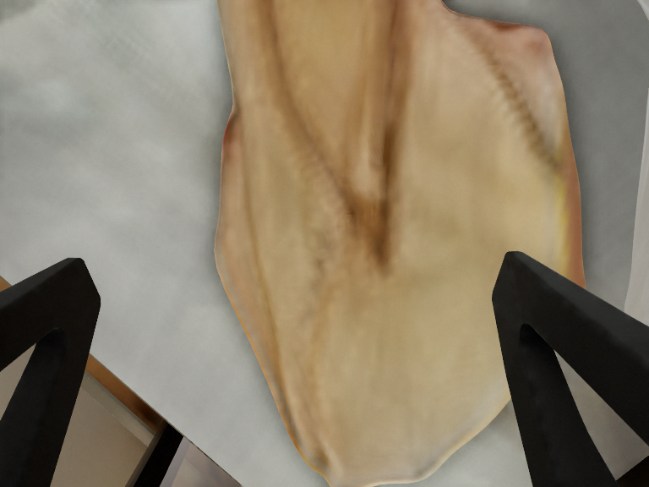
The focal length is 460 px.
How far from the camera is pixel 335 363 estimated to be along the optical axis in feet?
0.504

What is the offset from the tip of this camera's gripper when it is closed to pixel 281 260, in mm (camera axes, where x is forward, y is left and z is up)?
(47, 7, 2)

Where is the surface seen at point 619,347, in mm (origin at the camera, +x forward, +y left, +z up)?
(60, -38, -13)

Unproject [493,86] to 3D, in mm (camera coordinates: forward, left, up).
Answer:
(134, -49, 46)

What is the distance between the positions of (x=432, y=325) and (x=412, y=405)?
2.8 centimetres

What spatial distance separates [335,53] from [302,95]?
1.5 cm

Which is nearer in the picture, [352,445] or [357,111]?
[357,111]

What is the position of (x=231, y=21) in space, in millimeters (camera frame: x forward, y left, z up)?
(139, 28, 67)

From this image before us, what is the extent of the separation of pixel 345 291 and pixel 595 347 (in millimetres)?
87

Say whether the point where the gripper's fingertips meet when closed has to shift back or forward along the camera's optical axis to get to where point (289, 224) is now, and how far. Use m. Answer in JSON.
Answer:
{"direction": "forward", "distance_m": 0.043}

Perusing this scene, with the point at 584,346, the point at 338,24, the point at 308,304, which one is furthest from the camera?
the point at 308,304

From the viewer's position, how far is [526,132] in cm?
14.1

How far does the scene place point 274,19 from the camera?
0.137 m

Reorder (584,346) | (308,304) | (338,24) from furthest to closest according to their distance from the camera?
(308,304) → (338,24) → (584,346)

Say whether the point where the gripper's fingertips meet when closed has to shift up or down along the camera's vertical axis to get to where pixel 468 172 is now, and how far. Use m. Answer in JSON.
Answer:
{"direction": "up", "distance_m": 0.028}

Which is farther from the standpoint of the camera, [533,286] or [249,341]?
[249,341]

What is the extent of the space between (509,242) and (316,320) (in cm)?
6.6

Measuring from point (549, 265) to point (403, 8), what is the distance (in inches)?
3.64

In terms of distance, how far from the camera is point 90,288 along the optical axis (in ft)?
0.330

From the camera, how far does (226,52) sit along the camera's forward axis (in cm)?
14.6

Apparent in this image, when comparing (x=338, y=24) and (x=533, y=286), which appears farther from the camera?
(x=338, y=24)

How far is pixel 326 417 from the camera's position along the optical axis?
0.160 meters

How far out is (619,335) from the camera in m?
0.061

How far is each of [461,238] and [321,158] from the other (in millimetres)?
49

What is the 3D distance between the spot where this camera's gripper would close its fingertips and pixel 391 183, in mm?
55

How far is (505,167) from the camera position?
0.139 meters

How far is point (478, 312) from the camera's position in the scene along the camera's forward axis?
0.145m
